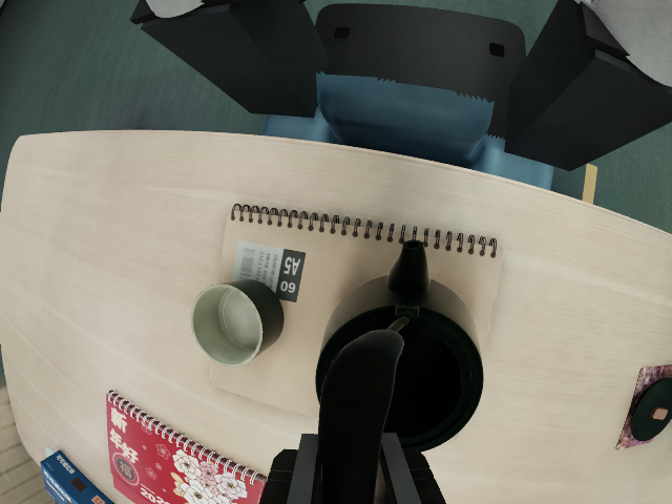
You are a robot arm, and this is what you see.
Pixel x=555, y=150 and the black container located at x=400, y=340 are 19.9in apart.
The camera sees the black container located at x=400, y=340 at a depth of 3.6in.
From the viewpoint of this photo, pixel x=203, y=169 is 10.2in away.
